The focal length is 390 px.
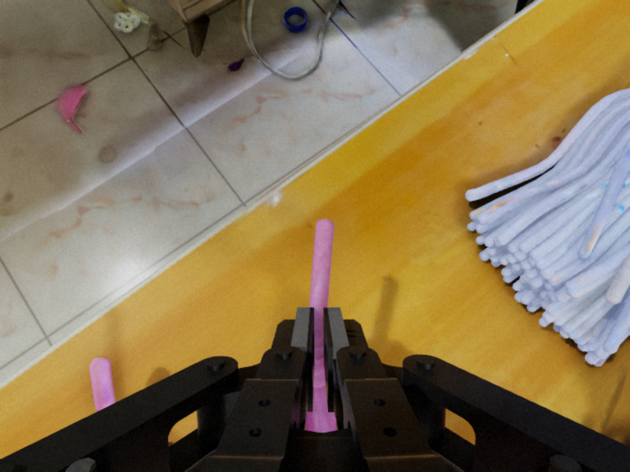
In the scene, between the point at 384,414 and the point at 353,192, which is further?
the point at 353,192

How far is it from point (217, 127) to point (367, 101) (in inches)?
11.97

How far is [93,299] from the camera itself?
65.4 cm

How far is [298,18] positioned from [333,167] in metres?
0.738

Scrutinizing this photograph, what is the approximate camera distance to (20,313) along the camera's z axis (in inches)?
25.30

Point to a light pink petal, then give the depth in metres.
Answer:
[105, 393], 0.168 metres

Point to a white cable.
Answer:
(319, 38)

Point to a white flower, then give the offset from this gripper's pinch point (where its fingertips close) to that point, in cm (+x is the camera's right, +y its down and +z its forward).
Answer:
[125,15], offset (-39.0, -49.2, 64.2)

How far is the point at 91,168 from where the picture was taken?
2.349 ft

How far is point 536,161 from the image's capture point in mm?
238

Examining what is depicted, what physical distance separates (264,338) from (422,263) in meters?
0.096

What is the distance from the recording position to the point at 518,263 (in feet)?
0.640

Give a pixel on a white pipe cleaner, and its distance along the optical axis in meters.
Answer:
[611,297], 0.168 meters

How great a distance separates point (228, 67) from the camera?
78.5 cm

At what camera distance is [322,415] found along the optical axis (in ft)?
0.523

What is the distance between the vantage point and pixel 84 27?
31.33 inches

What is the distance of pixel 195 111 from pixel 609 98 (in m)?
0.686

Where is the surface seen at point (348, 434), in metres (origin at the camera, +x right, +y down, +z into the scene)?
(0.007, 0.041, 0.080)

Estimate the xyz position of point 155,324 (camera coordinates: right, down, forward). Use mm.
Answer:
(-83, 46, 201)

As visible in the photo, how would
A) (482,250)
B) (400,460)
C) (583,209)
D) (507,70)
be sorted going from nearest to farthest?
(400,460) < (583,209) < (482,250) < (507,70)

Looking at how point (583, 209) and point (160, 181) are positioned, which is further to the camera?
point (160, 181)
